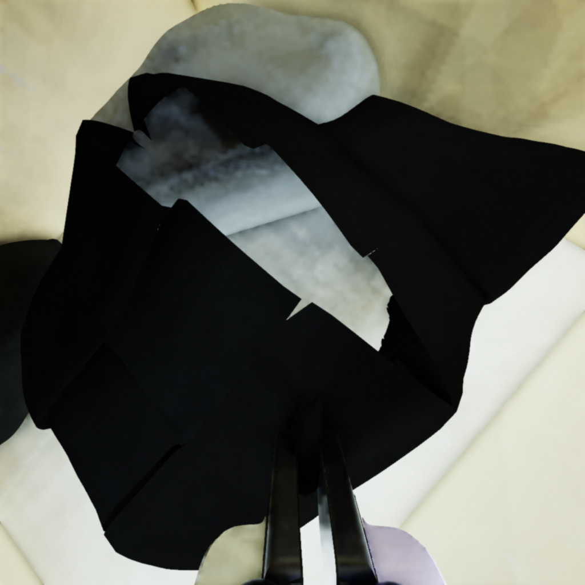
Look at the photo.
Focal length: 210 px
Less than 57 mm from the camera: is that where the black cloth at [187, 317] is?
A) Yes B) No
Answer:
B
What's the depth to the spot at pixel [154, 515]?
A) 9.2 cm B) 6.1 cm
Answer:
A
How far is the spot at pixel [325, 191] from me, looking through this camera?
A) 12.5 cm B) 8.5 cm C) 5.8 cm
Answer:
B
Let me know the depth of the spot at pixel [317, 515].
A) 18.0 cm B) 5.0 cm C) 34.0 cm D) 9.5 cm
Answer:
D
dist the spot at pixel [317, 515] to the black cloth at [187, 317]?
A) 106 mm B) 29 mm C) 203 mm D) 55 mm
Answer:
A
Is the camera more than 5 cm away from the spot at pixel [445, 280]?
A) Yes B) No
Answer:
A
